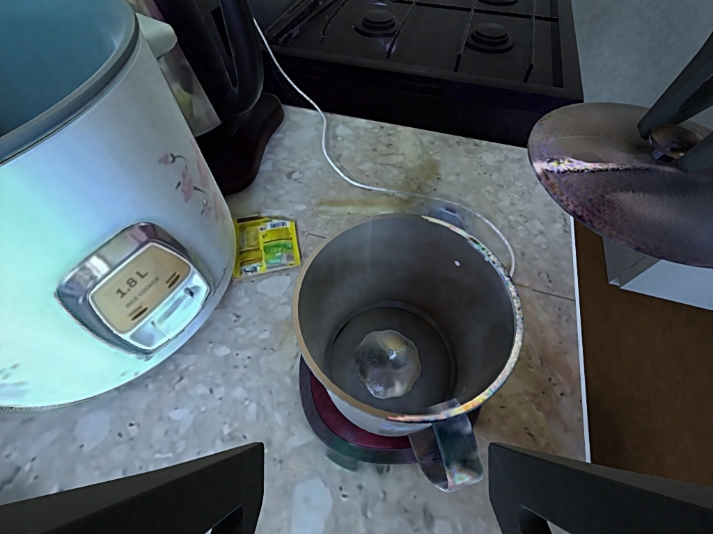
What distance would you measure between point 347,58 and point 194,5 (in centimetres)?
23.6

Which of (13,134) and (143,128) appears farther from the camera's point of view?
(143,128)

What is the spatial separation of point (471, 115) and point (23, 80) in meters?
0.512

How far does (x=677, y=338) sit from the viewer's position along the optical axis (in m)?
1.264

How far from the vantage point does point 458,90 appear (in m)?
0.461

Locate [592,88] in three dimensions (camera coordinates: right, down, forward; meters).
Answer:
(0.971, -0.734, 1.298)

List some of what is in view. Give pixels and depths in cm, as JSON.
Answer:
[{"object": "steel mug", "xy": [416, 272], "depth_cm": 24.7}, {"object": "white cable", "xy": [390, 190], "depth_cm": 38.1}]

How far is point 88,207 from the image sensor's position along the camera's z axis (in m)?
0.153

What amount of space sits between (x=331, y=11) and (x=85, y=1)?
54.8cm

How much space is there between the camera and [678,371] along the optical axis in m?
1.196

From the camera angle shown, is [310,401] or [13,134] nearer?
[13,134]

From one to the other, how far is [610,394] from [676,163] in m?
1.363

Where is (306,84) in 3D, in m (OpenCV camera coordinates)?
(-0.083, -0.305, 0.528)

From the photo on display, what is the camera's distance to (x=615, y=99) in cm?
130.5

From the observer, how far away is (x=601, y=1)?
3.568ft

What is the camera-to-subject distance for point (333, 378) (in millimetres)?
261

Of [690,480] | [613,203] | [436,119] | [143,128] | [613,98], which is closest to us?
[613,203]

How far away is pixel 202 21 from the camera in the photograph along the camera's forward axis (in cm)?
32.9
